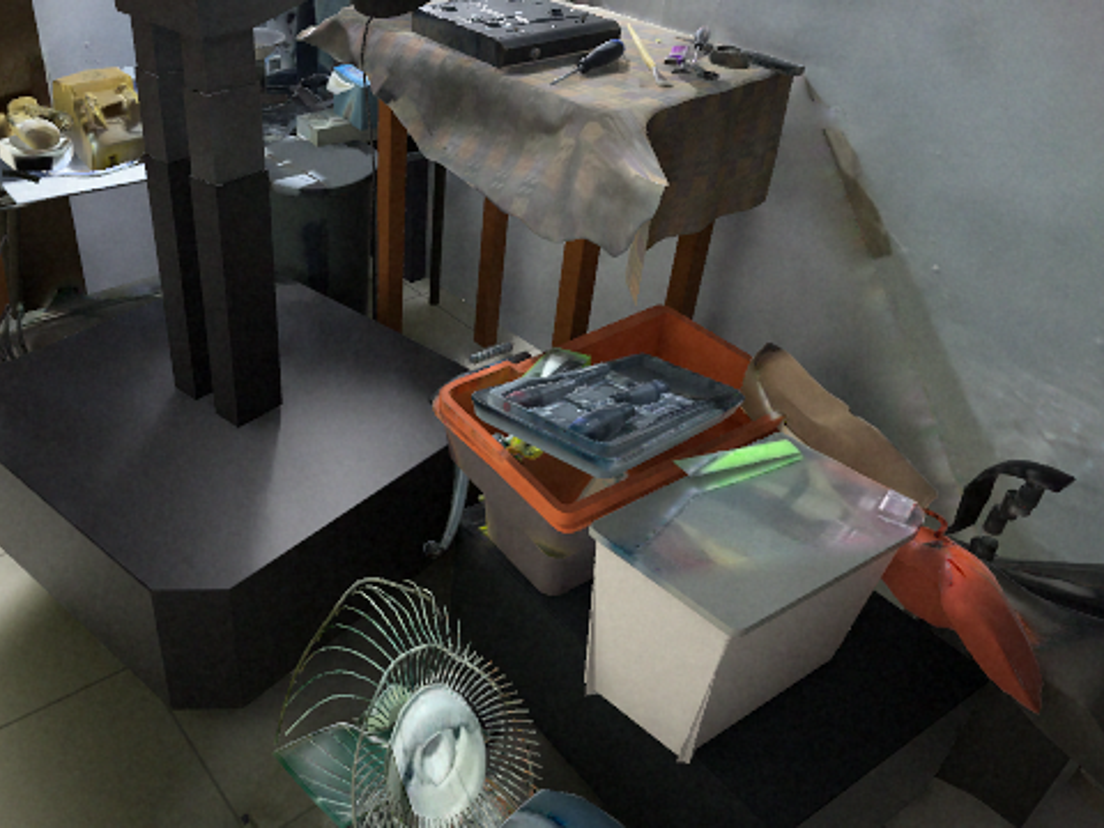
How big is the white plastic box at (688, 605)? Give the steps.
Physical size ≈ 36.5 cm
Endpoints: (585, 682), (866, 476)
Size in pixels = √((866 - 585)² + (682 - 476)²) = 348 px
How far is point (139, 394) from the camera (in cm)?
140.0
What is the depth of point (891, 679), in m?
1.071
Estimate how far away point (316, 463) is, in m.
1.285
